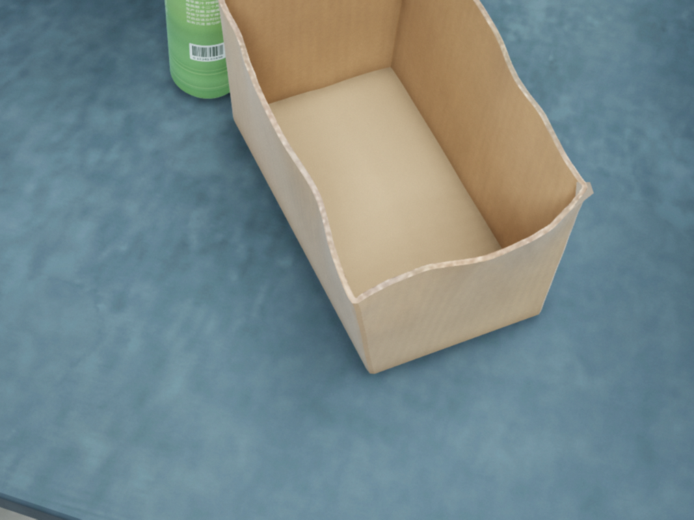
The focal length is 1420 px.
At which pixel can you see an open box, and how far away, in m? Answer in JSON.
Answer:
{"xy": [373, 172], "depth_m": 0.990}

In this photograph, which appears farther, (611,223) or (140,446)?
(611,223)

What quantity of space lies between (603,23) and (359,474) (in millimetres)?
407

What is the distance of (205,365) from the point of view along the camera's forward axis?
91.9 centimetres

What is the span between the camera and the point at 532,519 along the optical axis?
0.880 m

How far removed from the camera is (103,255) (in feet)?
3.130

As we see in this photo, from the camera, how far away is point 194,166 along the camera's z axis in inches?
39.02

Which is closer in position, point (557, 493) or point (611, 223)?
point (557, 493)

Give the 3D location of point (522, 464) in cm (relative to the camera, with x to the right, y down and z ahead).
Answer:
(11.1, 12.9, 89.7)

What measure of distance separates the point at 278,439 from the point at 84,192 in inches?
8.88

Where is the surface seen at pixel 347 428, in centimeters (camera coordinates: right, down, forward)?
(0.0, 10.7, 90.3)

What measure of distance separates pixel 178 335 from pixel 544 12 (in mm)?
380

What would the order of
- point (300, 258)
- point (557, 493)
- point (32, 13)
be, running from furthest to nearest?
point (32, 13) → point (300, 258) → point (557, 493)

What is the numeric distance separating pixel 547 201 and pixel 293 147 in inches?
8.25

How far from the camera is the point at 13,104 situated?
100.9 cm

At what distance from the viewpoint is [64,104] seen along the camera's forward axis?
1.011 meters

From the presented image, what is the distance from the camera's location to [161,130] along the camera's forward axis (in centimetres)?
100.4

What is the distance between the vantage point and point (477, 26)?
0.885m
